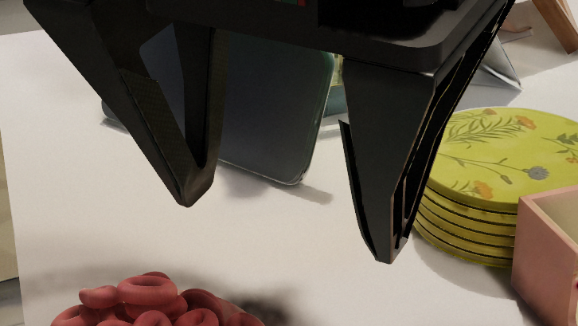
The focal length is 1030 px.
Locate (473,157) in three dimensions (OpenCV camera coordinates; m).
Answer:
(0.093, -0.003, 0.516)

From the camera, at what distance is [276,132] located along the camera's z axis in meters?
0.569

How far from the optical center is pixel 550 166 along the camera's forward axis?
19.94 inches

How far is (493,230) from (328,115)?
180mm

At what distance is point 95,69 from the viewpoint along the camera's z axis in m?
0.258

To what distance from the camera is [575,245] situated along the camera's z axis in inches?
16.86

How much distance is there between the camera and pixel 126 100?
26.3cm

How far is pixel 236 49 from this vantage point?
1.920 feet

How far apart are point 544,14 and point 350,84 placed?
1.686 feet

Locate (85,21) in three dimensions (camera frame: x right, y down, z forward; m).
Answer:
(-0.048, -0.034, 0.243)

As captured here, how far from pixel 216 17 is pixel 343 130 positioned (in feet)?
0.124

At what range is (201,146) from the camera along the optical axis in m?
0.297

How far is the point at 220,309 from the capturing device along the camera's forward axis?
17.71 inches

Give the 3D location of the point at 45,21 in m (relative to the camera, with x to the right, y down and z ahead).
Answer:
(-0.060, -0.035, 0.251)

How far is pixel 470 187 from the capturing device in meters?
0.491

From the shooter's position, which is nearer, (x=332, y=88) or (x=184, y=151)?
(x=184, y=151)

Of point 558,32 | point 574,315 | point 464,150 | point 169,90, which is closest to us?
point 574,315

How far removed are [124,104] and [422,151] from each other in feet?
0.256

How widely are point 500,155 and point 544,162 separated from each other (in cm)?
2.2

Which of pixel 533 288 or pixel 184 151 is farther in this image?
pixel 533 288

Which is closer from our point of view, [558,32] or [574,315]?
[574,315]

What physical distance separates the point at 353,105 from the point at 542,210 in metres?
0.266

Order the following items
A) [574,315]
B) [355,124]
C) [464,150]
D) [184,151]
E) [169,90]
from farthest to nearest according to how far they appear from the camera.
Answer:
1. [169,90]
2. [464,150]
3. [574,315]
4. [184,151]
5. [355,124]
